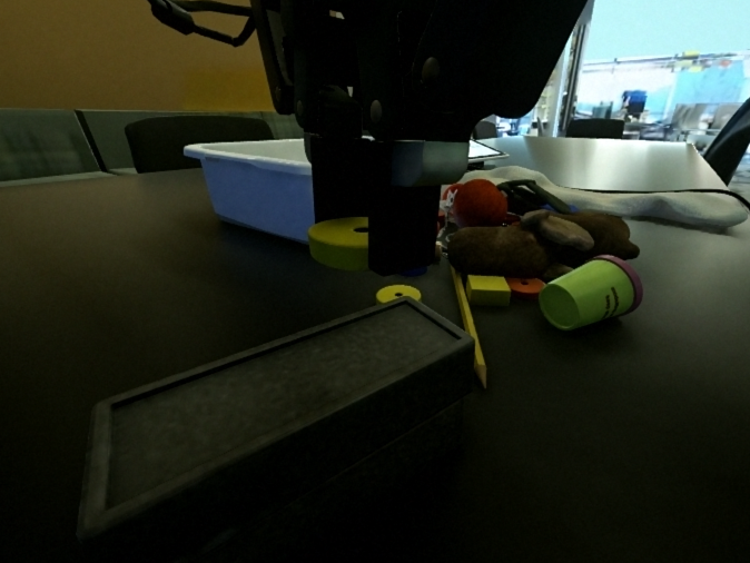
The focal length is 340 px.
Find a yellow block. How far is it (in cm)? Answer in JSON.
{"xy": [479, 295], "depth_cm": 27.6}
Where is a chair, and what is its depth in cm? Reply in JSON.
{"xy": [723, 145], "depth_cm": 137.3}
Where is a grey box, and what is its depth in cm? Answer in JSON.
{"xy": [369, 477], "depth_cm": 12.7}
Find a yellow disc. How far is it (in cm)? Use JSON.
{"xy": [328, 248], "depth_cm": 10.2}
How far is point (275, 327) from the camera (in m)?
0.249
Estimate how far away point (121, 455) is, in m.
0.094
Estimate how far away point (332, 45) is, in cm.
10.5
